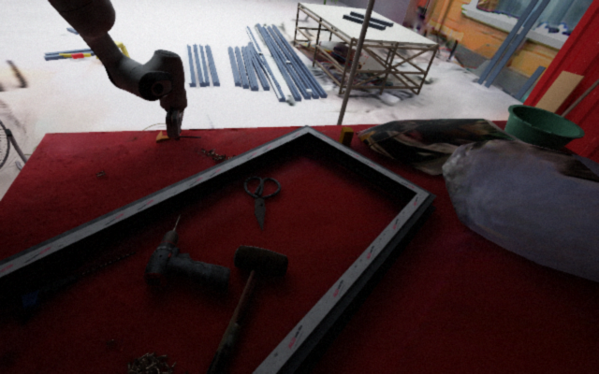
> How much distance separates the camera from the dark grey scissors at pixel [261, 206]?
854 mm
> The spot at [343, 135] or the pale bulging wrap at pixel [499, 196]: which one is farther away from the camera?
the spot at [343, 135]
> Check whether the distance from the camera to the mallet at pixel [260, 261] exceeds 300 mm. Yes or no?
yes
